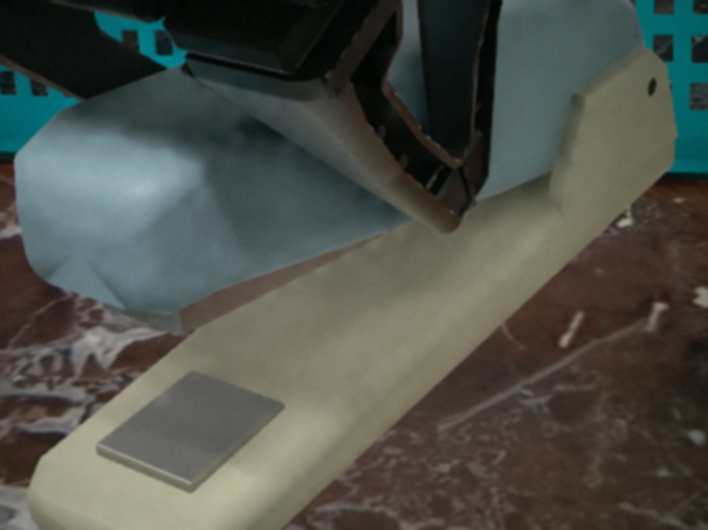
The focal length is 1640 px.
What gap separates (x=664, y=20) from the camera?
454mm

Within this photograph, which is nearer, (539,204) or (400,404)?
(400,404)

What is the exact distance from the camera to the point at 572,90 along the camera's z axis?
12.02 inches

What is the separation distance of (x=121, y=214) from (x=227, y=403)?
5.4cm

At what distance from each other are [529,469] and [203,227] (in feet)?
0.525

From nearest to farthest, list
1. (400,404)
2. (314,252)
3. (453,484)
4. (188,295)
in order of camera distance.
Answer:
1. (188,295)
2. (314,252)
3. (400,404)
4. (453,484)

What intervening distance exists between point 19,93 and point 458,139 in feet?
0.901

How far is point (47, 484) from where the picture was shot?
25.4 centimetres

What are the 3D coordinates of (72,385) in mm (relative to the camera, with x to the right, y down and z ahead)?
(-70, 30, 406)

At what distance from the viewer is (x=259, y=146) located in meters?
0.231

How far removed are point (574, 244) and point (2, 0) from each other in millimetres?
128

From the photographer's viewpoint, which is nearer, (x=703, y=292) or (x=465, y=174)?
(x=465, y=174)

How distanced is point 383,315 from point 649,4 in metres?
0.204

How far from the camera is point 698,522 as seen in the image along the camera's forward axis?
34.6 cm

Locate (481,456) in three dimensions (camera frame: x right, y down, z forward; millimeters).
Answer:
(29, 43, 370)

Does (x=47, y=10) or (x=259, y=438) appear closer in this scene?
(x=47, y=10)

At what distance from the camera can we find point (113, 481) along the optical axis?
25.2 cm

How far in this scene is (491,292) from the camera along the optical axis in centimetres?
29.0

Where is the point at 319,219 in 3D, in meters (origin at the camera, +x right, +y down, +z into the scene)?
(-0.005, -0.007, 0.247)

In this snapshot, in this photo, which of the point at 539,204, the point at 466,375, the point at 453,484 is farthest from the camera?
the point at 466,375

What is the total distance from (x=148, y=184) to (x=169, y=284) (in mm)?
15

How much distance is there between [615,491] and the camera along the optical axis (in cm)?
35.6

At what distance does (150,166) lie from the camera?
22.1 cm
